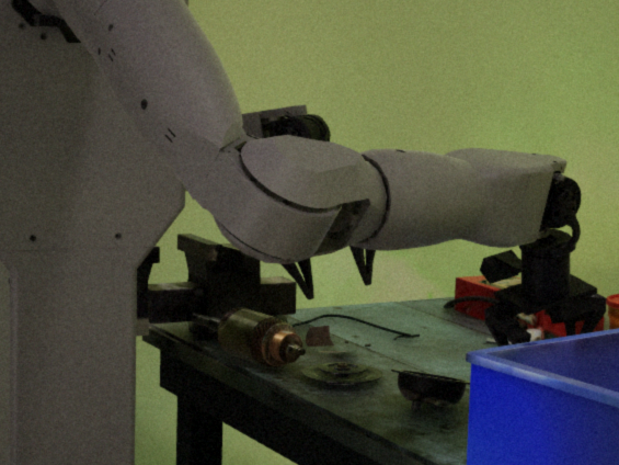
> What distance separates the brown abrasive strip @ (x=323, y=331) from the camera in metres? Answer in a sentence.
The distance from the camera to the brown abrasive strip @ (x=323, y=331) is 2.62 m.
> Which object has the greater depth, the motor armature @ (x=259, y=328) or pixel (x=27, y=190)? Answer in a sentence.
Depth comparison of the motor armature @ (x=259, y=328) and pixel (x=27, y=190): the farther is the motor armature @ (x=259, y=328).
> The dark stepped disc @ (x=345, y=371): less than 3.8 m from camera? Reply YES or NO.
YES
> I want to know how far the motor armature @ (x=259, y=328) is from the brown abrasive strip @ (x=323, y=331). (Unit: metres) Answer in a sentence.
From the motor armature @ (x=259, y=328) to the brown abrasive strip @ (x=323, y=331) it is 0.22 m.
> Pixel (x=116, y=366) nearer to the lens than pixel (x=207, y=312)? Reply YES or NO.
YES
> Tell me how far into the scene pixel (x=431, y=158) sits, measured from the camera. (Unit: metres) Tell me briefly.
Judging by eye, pixel (x=431, y=158) is 1.81 m from the camera.
